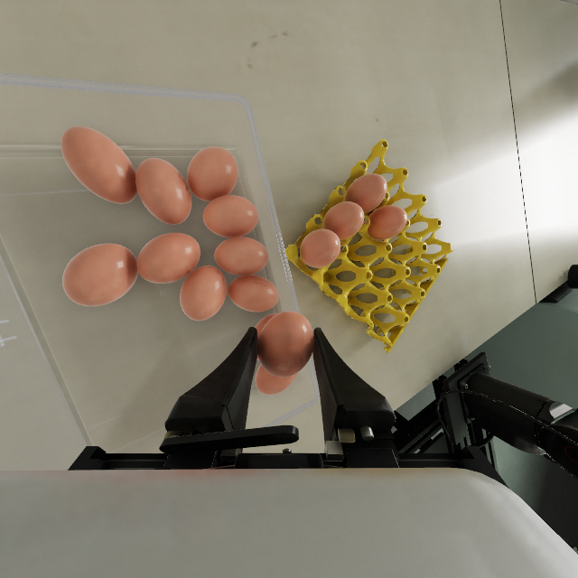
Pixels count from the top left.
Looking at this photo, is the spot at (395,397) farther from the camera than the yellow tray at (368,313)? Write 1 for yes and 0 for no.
1

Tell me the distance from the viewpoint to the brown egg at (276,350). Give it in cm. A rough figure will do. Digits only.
12

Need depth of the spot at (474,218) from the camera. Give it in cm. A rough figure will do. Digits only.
37

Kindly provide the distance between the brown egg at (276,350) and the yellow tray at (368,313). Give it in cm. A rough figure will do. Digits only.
17

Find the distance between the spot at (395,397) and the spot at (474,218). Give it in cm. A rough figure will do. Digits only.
40

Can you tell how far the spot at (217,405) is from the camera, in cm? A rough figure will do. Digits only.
7

